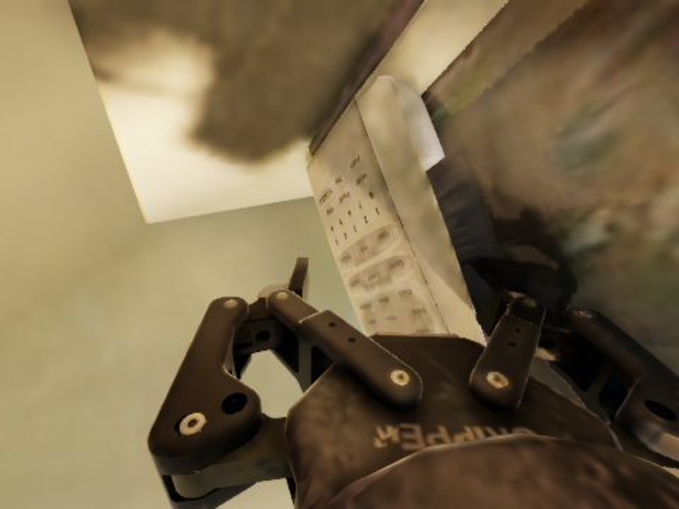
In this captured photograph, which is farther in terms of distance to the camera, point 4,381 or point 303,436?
point 4,381

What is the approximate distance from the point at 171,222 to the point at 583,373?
371 mm

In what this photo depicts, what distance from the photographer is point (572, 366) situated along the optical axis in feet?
0.382

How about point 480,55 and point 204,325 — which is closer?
point 204,325

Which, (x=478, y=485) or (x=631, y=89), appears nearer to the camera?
(x=478, y=485)

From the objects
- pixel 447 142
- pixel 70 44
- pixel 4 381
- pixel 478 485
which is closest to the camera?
pixel 478 485

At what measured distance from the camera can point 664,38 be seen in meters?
0.091

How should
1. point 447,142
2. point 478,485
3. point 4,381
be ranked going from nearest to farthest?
1. point 478,485
2. point 447,142
3. point 4,381

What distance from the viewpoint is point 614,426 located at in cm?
7.8

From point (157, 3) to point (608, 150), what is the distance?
0.651ft

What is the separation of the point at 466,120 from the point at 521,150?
3.3cm

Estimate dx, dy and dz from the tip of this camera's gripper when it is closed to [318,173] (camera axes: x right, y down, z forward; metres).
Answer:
(-0.045, -0.080, 0.087)

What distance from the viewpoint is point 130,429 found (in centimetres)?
26.1

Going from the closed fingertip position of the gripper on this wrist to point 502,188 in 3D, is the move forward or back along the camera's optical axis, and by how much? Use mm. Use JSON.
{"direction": "back", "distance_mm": 34}

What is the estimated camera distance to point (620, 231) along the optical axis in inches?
4.30

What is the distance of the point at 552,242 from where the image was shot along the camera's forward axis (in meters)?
0.128

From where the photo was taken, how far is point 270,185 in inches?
13.57

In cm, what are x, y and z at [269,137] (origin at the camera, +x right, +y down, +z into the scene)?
(-6.2, -10.3, 25.5)

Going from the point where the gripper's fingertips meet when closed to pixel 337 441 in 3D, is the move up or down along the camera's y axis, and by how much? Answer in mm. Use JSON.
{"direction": "down", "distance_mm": 36}

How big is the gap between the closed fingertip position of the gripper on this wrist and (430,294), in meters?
0.039

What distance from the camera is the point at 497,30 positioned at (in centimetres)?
12.8

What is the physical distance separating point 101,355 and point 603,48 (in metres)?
0.393

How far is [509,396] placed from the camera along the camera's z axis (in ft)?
0.233

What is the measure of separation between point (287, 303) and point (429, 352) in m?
0.053

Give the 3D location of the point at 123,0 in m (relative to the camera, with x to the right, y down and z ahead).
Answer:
(-0.094, -0.110, 0.125)

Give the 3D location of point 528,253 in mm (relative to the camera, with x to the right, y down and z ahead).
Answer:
(90, 0, 137)

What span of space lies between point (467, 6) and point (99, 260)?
361mm
